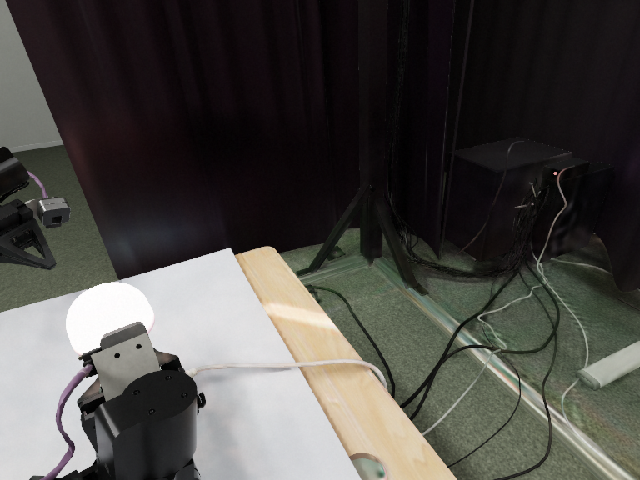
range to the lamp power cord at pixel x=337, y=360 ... 2 feet
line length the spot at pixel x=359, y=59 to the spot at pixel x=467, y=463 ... 5 feet
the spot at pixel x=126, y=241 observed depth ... 6 feet
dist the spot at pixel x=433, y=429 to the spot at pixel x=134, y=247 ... 5 feet
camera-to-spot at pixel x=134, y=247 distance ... 6 feet
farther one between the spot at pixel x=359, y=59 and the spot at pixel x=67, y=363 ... The spot at pixel x=359, y=59
